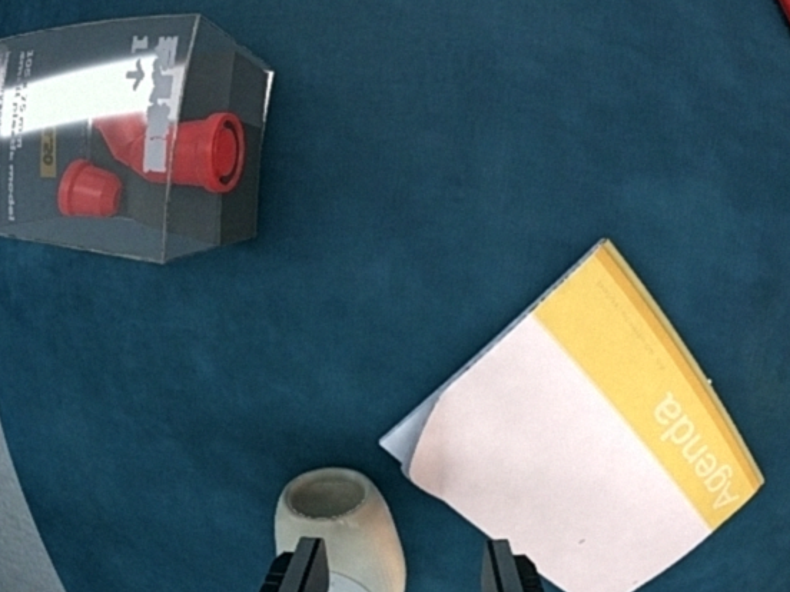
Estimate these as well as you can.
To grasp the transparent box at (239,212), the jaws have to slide left.
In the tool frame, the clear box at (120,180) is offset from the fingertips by 9 cm to the left, 12 cm up and 2 cm forward.
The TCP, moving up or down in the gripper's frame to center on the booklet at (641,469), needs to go 2 cm down.
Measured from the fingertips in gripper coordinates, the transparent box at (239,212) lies 7 cm to the left, 11 cm up and 7 cm forward.
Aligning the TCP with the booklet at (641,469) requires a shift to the right.
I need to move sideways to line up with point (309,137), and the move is 4 cm to the left.
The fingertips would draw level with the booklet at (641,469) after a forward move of 9 cm.
